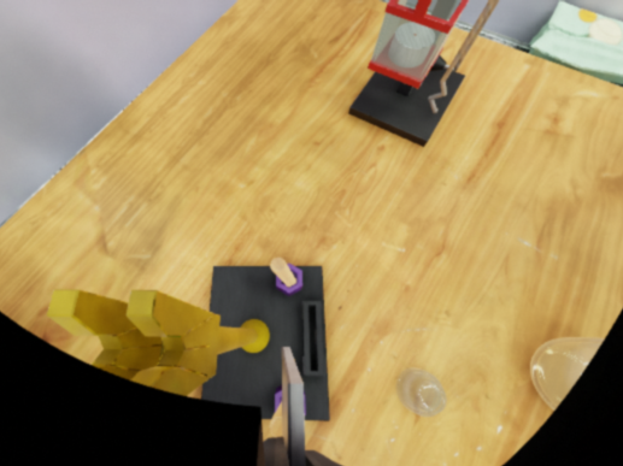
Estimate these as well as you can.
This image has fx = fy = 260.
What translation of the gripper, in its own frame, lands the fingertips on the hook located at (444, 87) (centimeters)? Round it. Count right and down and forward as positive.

(18, -20, 25)

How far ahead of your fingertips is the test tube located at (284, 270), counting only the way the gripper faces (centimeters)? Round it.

12

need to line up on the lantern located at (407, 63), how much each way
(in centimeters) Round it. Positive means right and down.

(10, -19)

